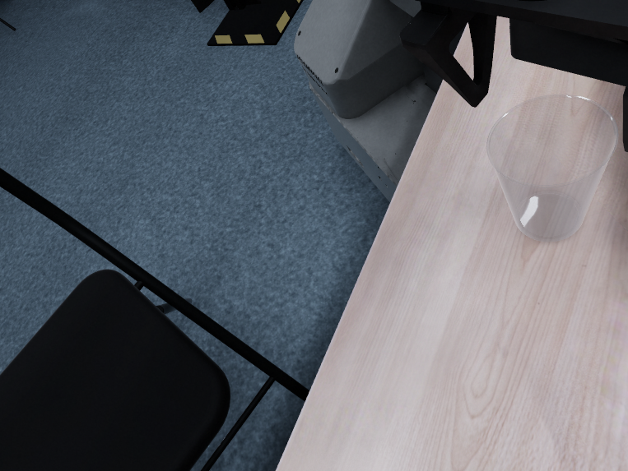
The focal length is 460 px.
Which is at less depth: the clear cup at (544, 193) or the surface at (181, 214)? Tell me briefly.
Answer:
Should be the clear cup at (544, 193).
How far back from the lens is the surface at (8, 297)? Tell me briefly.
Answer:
Looks like 1.57 meters.
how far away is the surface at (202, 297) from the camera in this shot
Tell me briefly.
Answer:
The surface at (202, 297) sits about 1.25 meters away.
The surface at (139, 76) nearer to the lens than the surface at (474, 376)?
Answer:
No
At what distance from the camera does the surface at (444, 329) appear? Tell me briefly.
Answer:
It's 0.35 meters away.
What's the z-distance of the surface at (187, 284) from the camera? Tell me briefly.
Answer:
Approximately 1.29 meters.
